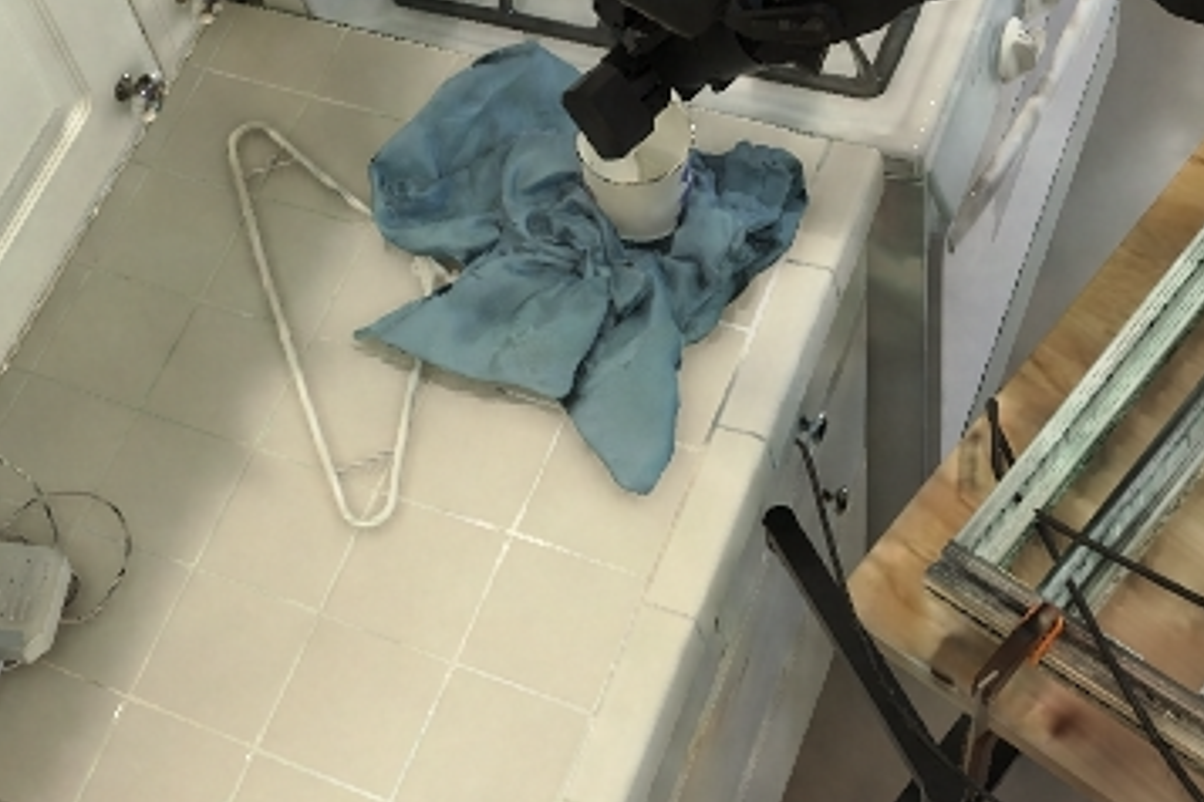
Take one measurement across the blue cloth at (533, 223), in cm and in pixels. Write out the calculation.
True size ≈ 32.0 cm
Opposite edges: (385, 141), (718, 326)
Size in the image = sqrt((718 - 385)^2 + (326 - 141)^2) = 381 px
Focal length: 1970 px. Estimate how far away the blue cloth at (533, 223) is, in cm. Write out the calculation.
Distance = focal length * true size / size in the image = 1970 * 32.0 / 381 = 165.5 cm
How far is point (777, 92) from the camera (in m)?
1.650
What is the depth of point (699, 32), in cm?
131.3
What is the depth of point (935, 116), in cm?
159.5
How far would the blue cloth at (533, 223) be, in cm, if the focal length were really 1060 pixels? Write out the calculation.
Distance = focal length * true size / size in the image = 1060 * 32.0 / 381 = 89.0 cm
